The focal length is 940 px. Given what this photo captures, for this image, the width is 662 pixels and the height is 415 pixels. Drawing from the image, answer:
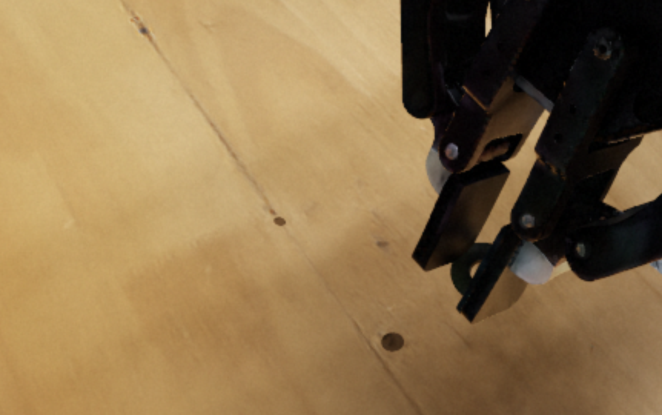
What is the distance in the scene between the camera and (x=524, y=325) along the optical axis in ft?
1.307

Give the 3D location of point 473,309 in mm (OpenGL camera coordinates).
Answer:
(43, -31, -284)

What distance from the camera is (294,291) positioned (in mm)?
406

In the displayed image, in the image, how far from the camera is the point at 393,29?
19.90 inches

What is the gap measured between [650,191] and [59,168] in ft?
0.916

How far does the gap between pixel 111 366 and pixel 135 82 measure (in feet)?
0.520

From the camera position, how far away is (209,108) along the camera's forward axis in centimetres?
46.8

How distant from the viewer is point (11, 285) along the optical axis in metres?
0.406

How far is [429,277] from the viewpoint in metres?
0.412

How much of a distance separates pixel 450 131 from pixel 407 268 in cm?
15.0

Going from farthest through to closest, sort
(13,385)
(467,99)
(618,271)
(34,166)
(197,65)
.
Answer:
(197,65)
(34,166)
(13,385)
(467,99)
(618,271)

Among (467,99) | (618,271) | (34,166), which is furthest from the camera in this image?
(34,166)

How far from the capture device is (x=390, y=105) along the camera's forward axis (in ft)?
1.550

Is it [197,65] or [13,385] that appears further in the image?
[197,65]

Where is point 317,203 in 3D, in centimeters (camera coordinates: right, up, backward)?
(-0.6, 0.2, -43.5)

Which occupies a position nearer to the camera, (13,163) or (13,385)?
(13,385)

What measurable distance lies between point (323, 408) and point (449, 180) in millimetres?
134

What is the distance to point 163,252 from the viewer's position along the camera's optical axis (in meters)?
0.417

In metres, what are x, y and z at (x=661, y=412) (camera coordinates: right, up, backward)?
(0.133, -0.082, -0.375)

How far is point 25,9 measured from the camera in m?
0.508

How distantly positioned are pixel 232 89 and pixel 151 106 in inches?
1.62

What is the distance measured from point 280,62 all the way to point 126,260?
0.138 m

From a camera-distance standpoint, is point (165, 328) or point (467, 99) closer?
point (467, 99)
